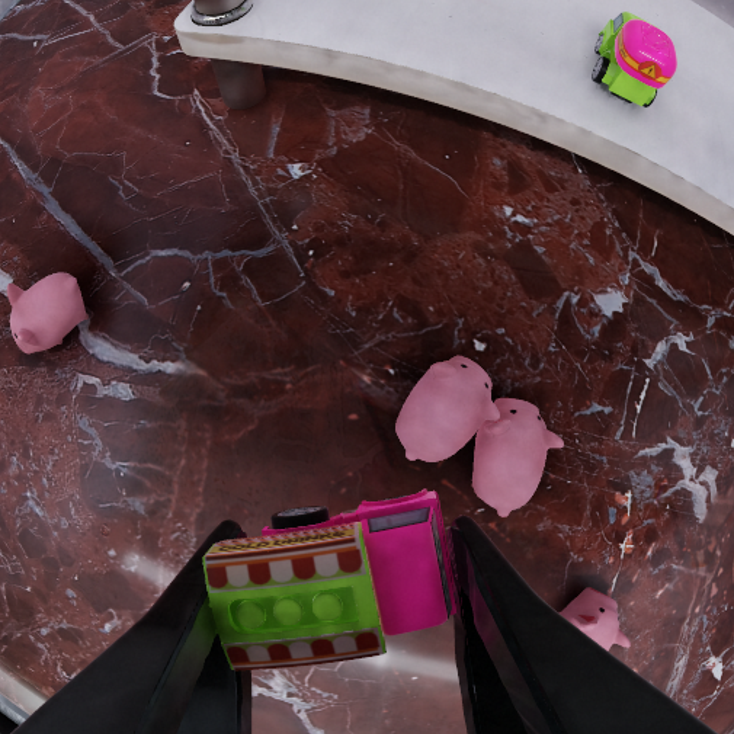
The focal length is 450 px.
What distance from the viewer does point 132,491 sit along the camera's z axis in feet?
0.59

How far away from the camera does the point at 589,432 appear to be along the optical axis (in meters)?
0.19

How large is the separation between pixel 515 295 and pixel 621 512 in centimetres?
12.0

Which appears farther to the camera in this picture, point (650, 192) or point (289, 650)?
point (650, 192)

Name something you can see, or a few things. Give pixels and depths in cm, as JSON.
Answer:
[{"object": "pink toy vehicle", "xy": [265, 587], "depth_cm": 6.9}]

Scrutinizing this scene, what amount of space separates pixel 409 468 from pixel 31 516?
0.624 feet

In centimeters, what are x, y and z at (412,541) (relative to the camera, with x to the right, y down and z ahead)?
(0.8, 3.1, 7.5)

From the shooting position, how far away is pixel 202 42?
5.98 inches

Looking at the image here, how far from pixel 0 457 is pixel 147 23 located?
29.4cm

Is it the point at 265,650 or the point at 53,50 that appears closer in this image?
the point at 265,650

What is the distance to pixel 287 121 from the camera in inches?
8.33

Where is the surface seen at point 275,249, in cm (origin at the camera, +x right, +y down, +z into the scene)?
(-4.3, -5.4, 20.0)

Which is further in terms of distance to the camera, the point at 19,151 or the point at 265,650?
the point at 19,151

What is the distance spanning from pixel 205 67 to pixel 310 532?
0.877 ft

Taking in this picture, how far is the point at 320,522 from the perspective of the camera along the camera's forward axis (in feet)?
0.30

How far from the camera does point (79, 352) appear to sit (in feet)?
0.61

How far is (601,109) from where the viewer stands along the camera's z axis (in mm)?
148

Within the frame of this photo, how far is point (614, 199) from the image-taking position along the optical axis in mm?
215
